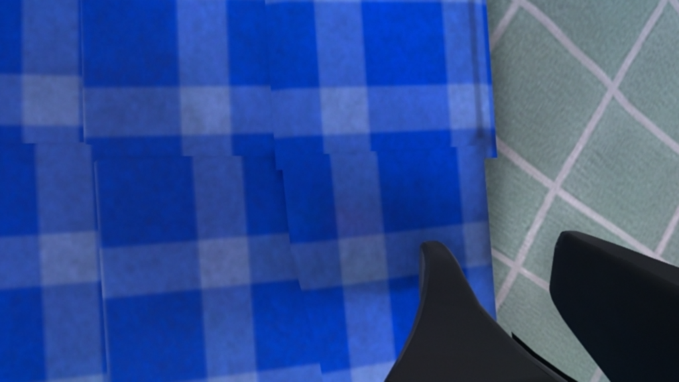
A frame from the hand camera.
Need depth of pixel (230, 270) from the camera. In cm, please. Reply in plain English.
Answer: Pixel (230, 270) sits 11.7 cm from the camera.
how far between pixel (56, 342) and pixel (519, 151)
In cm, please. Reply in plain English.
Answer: distance from pixel (56, 342) to pixel (519, 151) is roughly 15.2 cm
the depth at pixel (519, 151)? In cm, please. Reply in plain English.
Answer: Looking through the camera, pixel (519, 151) is about 13.8 cm away.
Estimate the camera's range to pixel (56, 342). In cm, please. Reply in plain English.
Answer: Pixel (56, 342) appears at a camera distance of 10.9 cm.
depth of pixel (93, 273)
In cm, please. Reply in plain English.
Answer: In this image, the depth of pixel (93, 273) is roughly 11.1 cm.
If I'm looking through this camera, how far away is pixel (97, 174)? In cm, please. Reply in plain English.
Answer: Seen from the camera, pixel (97, 174) lies at a depth of 11.2 cm.
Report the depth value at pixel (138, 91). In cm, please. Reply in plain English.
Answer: Along the camera's viewing axis, pixel (138, 91) is 11.4 cm out.
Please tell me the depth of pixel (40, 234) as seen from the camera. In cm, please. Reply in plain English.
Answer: The picture puts pixel (40, 234) at a depth of 10.9 cm.
